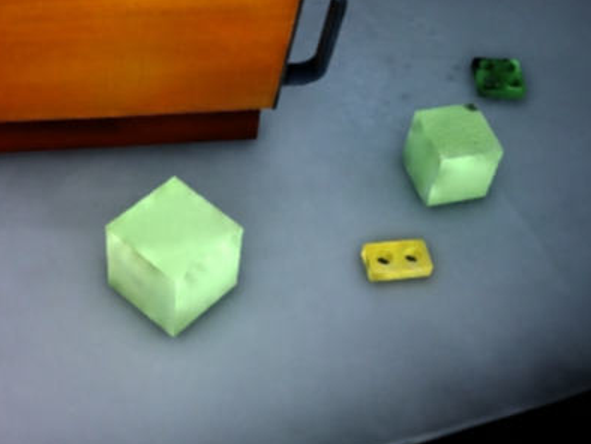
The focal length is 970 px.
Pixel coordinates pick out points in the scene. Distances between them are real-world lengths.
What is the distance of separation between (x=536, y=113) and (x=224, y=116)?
265 millimetres

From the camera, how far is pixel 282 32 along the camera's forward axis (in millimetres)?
595

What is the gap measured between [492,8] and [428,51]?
9.6 centimetres

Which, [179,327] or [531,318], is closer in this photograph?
[179,327]

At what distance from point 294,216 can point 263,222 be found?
0.024 m

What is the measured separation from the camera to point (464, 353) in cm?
63.7

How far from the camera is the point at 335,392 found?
0.607 meters

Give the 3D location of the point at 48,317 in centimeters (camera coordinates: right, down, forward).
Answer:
(-15.6, 6.0, 61.7)

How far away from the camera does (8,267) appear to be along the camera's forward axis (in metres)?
0.637

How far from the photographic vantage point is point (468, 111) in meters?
0.710

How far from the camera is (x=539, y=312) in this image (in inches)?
26.19

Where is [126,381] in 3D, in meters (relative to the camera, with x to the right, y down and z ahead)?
(-0.103, 0.098, 0.595)

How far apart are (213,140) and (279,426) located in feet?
0.784

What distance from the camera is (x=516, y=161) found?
757 mm

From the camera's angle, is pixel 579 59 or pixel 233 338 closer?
pixel 233 338

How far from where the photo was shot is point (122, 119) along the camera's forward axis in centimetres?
69.3
